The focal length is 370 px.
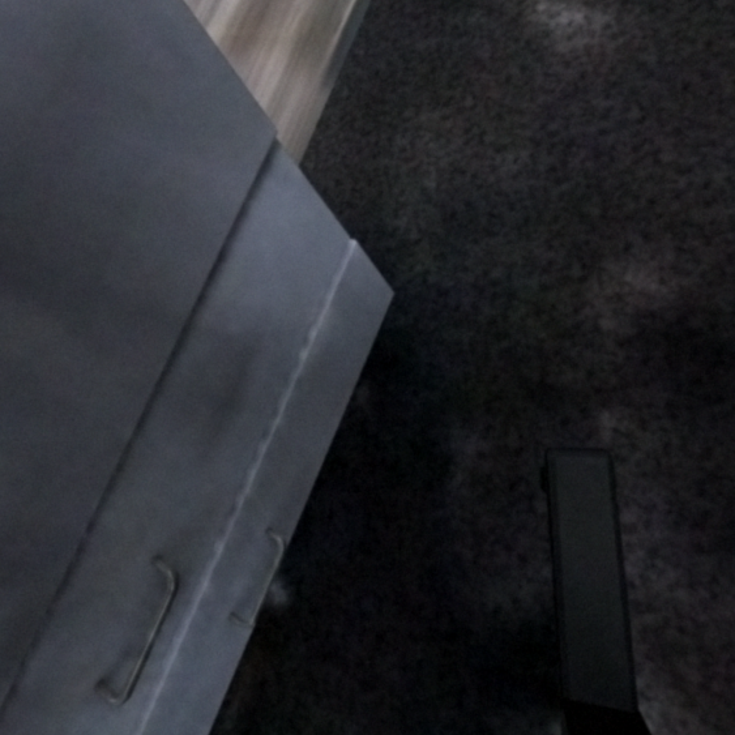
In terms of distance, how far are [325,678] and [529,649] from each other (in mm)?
294

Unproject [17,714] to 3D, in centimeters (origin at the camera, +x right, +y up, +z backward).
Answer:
(-22.5, -22.4, -25.7)

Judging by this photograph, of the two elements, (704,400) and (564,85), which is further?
(564,85)

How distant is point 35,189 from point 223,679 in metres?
0.557

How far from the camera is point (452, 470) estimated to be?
544 mm

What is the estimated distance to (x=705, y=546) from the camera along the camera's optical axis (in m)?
0.422

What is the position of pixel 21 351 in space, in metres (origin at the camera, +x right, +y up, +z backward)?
(-0.162, 0.008, -0.185)

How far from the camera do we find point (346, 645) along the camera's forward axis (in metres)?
0.551

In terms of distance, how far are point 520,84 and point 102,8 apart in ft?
2.243

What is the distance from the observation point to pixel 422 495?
1.813ft

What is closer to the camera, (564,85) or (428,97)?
(564,85)

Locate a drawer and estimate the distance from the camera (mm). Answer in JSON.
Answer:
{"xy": [263, 526], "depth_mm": 434}

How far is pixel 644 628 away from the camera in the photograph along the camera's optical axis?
1.409 ft

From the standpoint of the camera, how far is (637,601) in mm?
436

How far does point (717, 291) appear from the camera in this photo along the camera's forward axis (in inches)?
18.29

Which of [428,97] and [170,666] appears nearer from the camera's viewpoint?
[170,666]

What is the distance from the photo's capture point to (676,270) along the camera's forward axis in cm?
48.6

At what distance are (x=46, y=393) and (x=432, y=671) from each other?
1.831 feet
